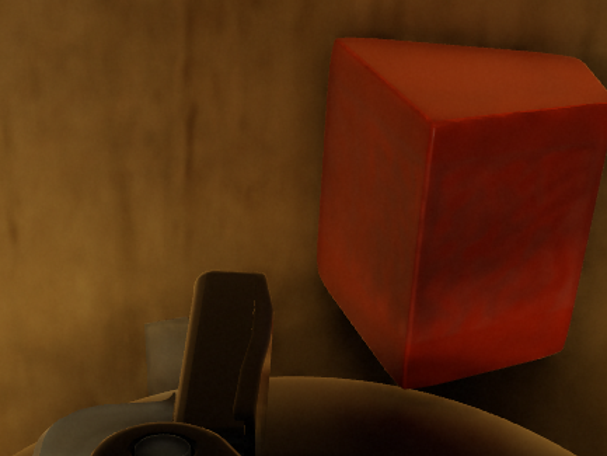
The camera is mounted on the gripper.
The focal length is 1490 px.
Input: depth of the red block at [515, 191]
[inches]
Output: It's 8.0 inches away.
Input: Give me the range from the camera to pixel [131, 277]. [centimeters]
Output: Its depth is about 24.0 centimeters.
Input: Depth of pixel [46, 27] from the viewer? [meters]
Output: Approximately 0.224 meters.
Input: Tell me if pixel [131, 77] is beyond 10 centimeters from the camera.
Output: Yes.
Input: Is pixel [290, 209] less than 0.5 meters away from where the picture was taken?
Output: Yes.
